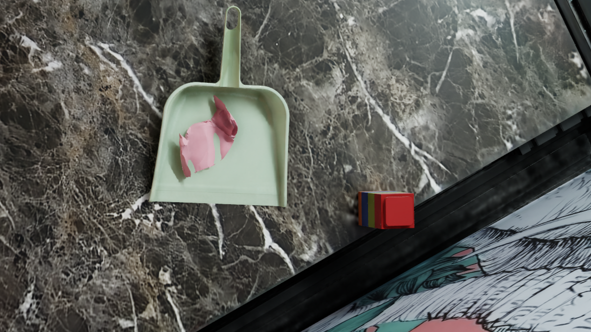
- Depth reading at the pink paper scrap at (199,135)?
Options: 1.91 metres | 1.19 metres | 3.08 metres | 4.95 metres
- 1.91 metres
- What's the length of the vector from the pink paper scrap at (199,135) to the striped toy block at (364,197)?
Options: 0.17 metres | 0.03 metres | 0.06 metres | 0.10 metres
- 0.17 metres
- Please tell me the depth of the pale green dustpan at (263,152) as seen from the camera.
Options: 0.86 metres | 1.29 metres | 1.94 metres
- 1.94 metres
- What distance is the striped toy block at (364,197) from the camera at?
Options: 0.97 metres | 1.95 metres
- 1.95 metres
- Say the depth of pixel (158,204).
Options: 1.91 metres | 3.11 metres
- 1.91 metres
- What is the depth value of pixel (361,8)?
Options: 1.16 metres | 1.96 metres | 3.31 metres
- 1.96 metres
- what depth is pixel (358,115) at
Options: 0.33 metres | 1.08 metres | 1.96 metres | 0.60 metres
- 1.96 metres
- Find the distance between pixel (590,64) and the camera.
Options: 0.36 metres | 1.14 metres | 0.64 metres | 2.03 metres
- 2.03 metres
